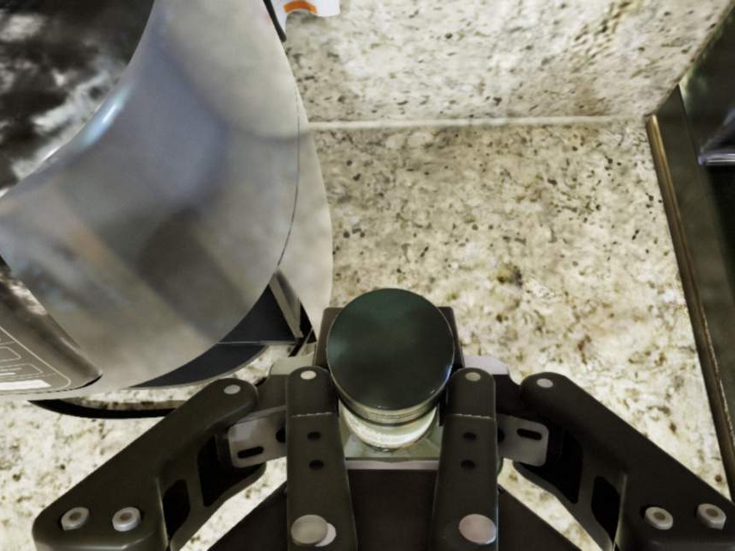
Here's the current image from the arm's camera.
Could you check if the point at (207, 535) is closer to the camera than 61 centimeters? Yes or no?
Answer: yes
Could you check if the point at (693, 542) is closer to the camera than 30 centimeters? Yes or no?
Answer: yes
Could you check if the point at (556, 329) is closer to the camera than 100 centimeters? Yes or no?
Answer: yes
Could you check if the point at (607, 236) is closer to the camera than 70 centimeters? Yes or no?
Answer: yes
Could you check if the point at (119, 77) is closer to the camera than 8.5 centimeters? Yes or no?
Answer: no
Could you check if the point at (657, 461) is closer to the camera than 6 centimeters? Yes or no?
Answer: no
